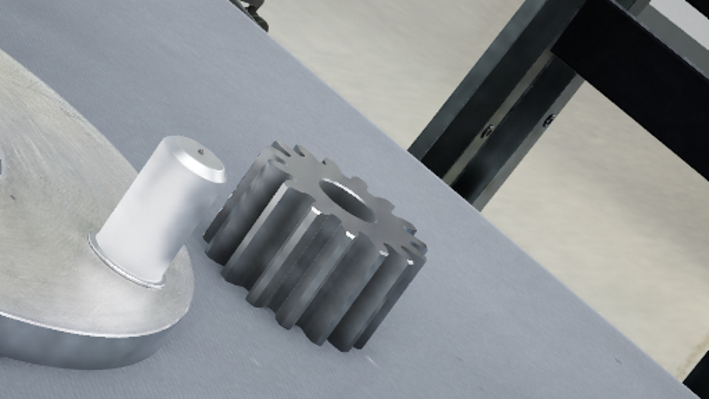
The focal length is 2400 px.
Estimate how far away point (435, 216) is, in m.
0.644
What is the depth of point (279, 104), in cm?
64.5
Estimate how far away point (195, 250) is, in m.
0.508
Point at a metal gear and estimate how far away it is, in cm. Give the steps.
Pixel: (328, 268)
Endpoints: (233, 191), (394, 303)
Span in the image = sqrt((394 - 233)^2 + (303 - 191)^2) = 196 px
Real span ≈ 4.2 cm
Depth = focal length * real span / span in the image = 2400 * 4.2 / 196 = 51.4 cm
